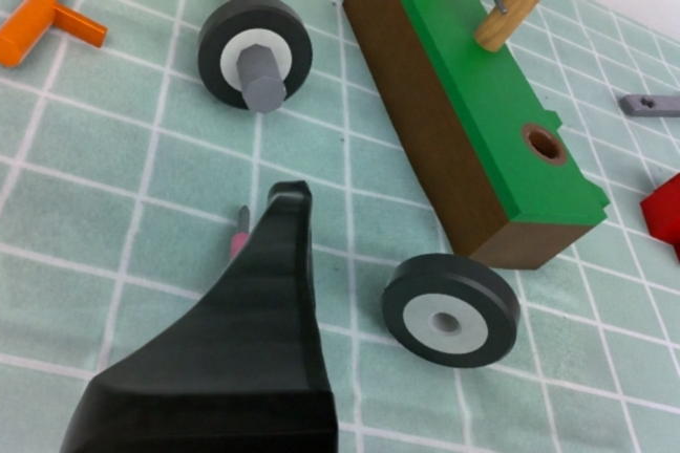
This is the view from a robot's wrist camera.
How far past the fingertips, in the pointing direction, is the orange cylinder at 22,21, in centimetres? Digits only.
16.7
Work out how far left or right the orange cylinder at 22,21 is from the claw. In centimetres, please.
15.1 left
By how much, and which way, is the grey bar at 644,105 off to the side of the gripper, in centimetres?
23.9 right
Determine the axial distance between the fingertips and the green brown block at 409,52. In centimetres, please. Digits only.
23.1
